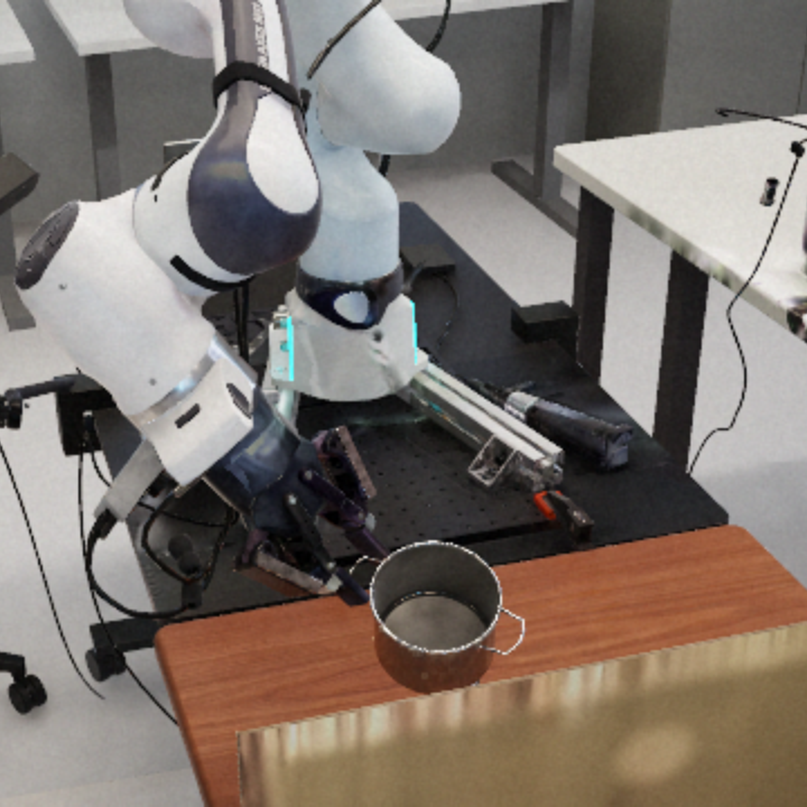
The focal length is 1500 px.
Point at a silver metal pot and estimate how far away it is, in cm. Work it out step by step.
Position in the image: (431, 635)
Edge pixels: (374, 635), (501, 594)
Size in pixels = √((501 - 374)² + (635 - 594)²) = 133 px
Actual size ≈ 9.9 cm
Distance = focal length × actual size / size in pixels = 1500 × 9.9 / 133 = 111.7 cm
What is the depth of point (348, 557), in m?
1.49
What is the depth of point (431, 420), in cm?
172.7
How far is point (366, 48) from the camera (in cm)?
147.8
